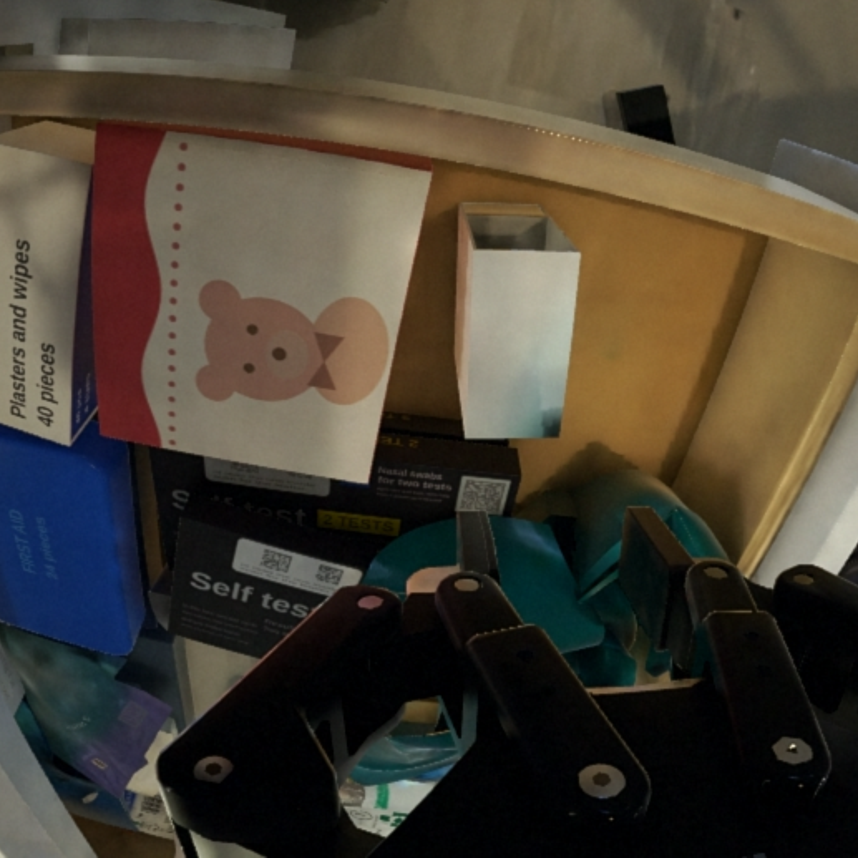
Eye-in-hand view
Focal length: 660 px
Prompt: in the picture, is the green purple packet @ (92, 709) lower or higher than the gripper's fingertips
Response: lower

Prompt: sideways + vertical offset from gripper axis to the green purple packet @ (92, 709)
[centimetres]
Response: left 25.8 centimetres and down 21.0 centimetres

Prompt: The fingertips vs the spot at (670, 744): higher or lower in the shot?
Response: higher

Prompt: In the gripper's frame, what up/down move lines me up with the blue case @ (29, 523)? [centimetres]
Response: down 5.7 centimetres

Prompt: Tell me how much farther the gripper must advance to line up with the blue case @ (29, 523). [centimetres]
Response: 11.8 centimetres

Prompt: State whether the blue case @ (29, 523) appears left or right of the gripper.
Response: left

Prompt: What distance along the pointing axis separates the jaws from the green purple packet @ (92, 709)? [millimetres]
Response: 151 millimetres

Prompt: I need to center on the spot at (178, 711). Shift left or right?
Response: left

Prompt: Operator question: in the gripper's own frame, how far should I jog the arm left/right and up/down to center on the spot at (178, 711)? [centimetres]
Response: left 21.9 centimetres and down 24.6 centimetres

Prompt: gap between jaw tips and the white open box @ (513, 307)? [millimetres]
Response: 88 millimetres

